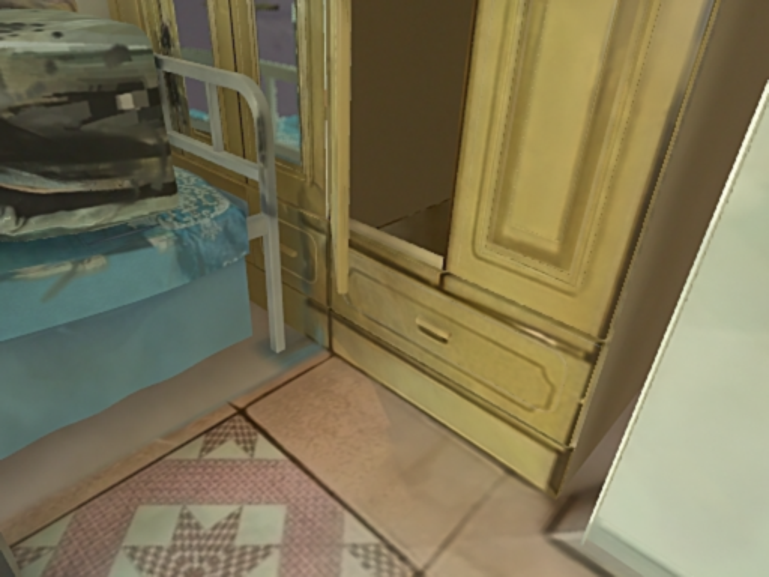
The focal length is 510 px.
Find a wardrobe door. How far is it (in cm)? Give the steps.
Pixel: (588, 194)
Endpoints: (465, 105), (665, 171)
Span in the image = sqrt((665 - 465)**2 + (171 - 105)**2) = 211 px
Physical span ~ 29.6 cm
Depth = focal length * physical span / span in the image = 510 * 29.6 / 211 = 71.5 cm
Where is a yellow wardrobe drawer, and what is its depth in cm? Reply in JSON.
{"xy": [500, 370], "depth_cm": 91.8}
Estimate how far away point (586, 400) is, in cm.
83.0
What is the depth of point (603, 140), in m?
0.660
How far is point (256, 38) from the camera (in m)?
1.047
